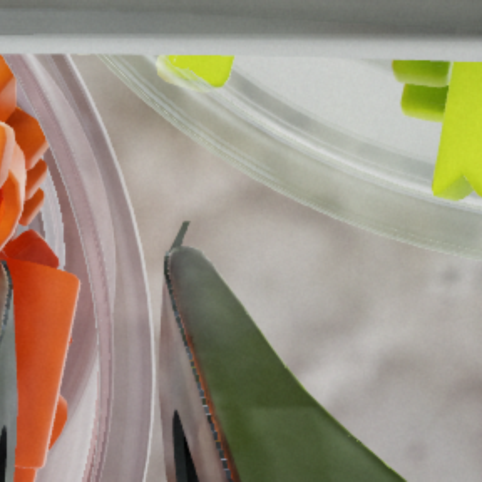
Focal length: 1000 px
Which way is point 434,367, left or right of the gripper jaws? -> Right
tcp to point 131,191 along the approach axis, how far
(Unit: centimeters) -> 7.0 centimeters
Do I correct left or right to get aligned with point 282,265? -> Right
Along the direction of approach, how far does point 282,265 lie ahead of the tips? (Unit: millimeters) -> 58 millimeters
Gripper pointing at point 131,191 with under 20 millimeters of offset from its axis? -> No
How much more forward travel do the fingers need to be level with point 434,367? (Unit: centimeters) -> 4.3 centimeters
